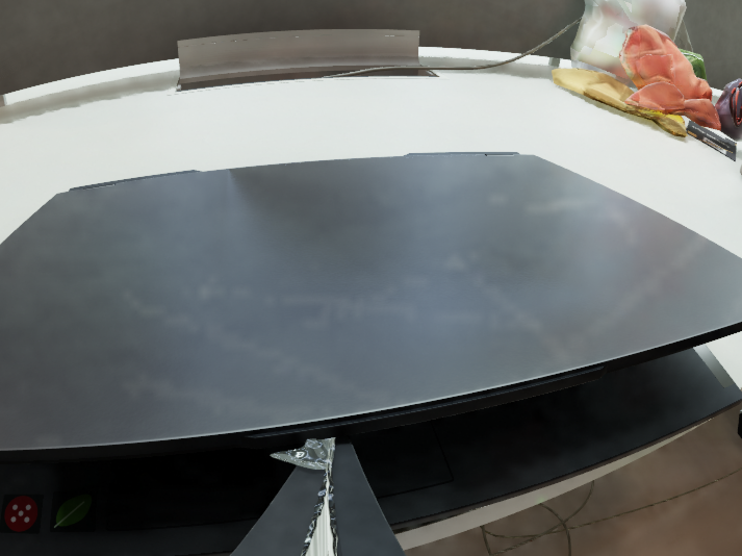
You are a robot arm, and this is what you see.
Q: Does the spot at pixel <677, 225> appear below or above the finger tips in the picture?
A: The spot at pixel <677, 225> appears above the finger tips in the picture.
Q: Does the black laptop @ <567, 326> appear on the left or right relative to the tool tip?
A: Right, no doubt.
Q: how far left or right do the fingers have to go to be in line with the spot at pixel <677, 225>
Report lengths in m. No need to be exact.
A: Around 0.17 meters right.
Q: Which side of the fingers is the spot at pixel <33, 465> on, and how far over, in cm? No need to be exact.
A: About 12 centimeters left, I think.
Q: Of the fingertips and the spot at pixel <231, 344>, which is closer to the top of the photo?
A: The spot at pixel <231, 344> is closer to the top edge than the fingertips.
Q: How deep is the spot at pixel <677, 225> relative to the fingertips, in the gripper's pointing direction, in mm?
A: Around 126 millimeters forward.
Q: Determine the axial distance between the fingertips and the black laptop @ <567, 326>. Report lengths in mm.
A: Around 30 millimeters to go.
